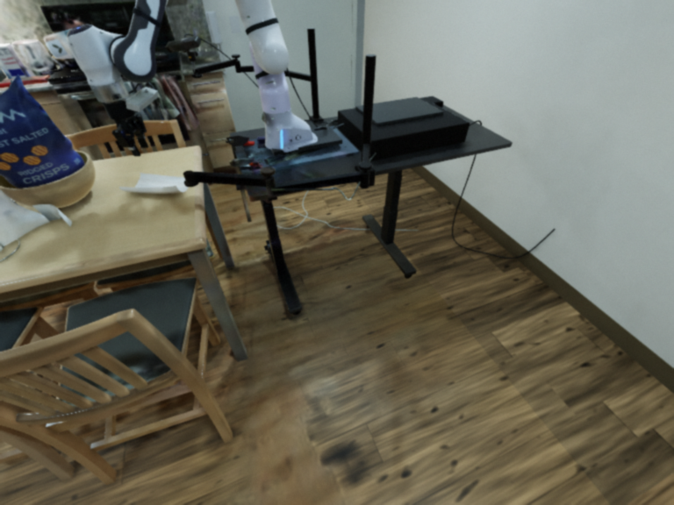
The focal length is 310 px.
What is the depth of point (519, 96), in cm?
169.2
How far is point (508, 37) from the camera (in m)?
1.66
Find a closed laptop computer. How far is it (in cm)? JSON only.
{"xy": [406, 113], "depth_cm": 140.8}
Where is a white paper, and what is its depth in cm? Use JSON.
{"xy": [178, 185], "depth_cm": 122.2}
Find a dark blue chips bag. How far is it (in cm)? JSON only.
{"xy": [42, 155], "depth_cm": 95.5}
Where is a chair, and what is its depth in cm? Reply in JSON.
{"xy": [107, 344], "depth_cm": 107.7}
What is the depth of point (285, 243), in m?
2.14
